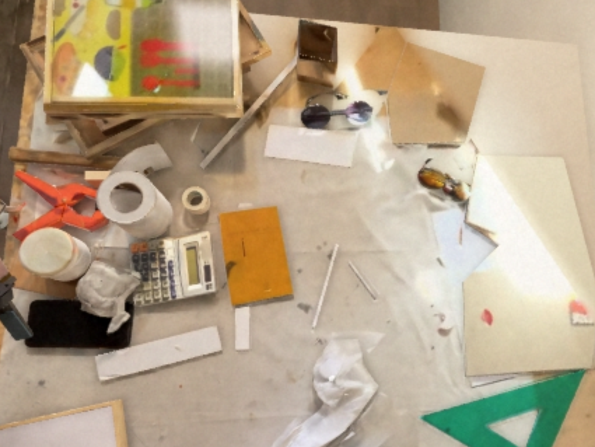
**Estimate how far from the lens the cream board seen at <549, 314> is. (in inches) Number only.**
30.1

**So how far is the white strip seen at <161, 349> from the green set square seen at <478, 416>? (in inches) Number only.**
21.6

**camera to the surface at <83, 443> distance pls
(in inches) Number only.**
27.8

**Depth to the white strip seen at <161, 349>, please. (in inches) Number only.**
30.1

